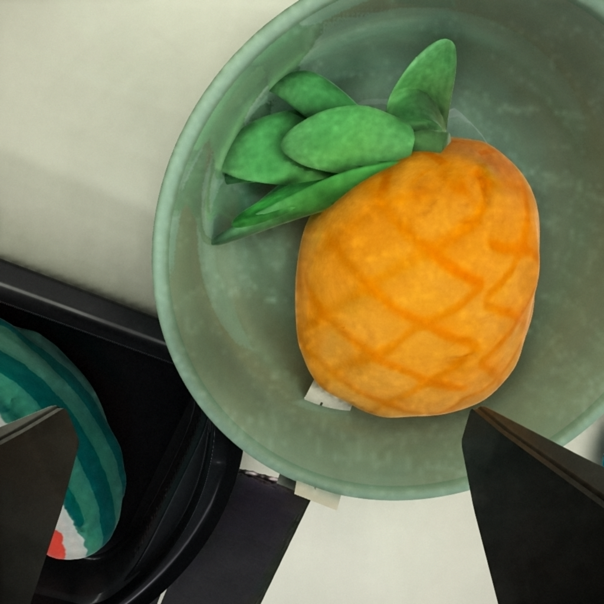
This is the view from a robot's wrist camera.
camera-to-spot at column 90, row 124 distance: 25.8 cm
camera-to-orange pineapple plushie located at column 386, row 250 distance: 20.3 cm
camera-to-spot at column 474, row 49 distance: 22.7 cm
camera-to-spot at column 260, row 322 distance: 25.7 cm
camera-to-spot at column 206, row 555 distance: 33.8 cm
